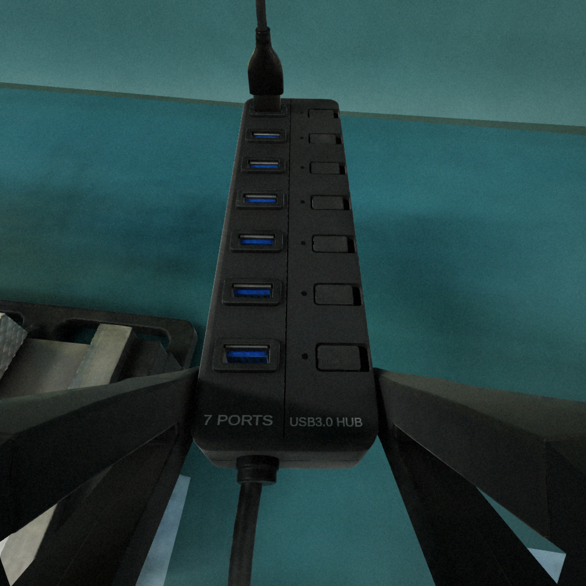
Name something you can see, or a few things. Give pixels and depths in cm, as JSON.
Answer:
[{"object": "dark grey usb cable", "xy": [261, 3], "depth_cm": 13.6}, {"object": "black usb hub", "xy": [293, 393], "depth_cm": 9.3}, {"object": "black usb plug", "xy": [267, 96], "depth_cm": 16.4}]

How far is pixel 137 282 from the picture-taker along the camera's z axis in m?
0.26

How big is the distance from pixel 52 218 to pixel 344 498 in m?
0.29

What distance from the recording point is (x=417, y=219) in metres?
0.30

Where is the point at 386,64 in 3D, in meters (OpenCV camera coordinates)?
(0.089, -0.217, 0.350)

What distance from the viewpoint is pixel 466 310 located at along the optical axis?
0.25 meters

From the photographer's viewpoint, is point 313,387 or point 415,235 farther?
point 415,235

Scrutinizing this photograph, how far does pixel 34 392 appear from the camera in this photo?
18.4 cm

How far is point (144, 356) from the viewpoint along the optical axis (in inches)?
6.91

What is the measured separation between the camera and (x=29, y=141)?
35.8cm

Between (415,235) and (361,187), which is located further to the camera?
(361,187)

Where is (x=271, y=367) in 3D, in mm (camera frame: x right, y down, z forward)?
(-5, 19, 95)

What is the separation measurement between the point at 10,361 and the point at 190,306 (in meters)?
0.10

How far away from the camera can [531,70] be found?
1.107ft

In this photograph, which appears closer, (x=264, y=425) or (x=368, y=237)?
(x=264, y=425)

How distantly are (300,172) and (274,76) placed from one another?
1.80 inches

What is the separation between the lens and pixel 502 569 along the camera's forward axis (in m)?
0.06

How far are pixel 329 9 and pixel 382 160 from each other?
0.450 ft
